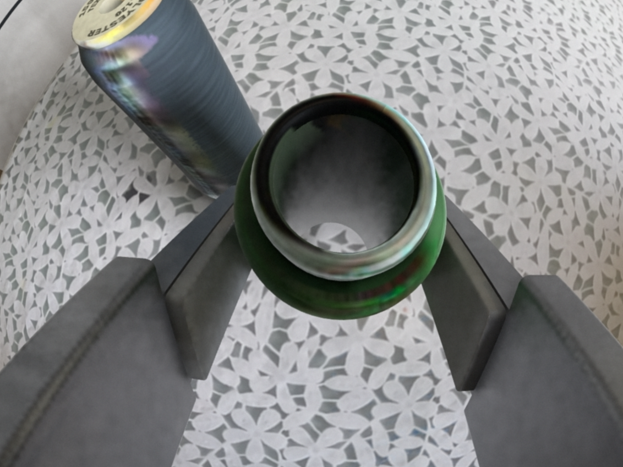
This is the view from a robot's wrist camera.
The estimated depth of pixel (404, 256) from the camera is 0.04 meters.
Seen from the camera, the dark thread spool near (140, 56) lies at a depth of 0.07 meters.
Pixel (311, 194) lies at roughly 0.09 meters from the camera.
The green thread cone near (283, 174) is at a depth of 0.05 meters.
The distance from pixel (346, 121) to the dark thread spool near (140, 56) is 0.06 meters.
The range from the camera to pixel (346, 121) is 0.05 meters.
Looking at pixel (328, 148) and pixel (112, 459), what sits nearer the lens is pixel (112, 459).
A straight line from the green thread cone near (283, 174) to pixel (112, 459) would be 0.05 meters long.
